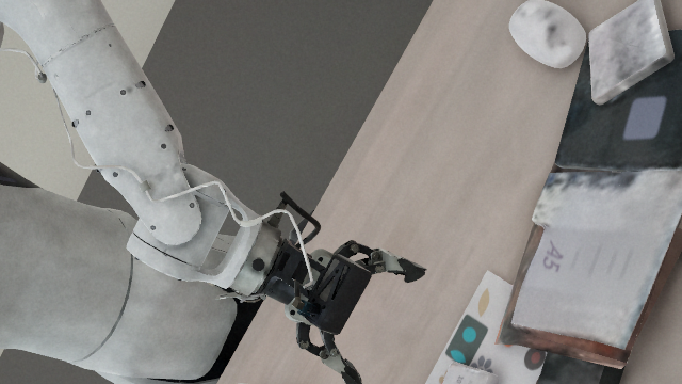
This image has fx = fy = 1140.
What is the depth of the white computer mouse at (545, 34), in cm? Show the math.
Actual size ~ 6.1 cm
Edge pixels: (531, 56), (563, 8)
Apparent size = sqrt((563 - 531)**2 + (56 - 8)**2) = 58 px
Distance from the camera = focal length * actual size / apparent size = 1140 * 6.1 / 58 = 119.9 cm
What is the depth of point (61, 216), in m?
1.490
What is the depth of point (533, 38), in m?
1.271
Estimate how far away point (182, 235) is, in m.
1.087
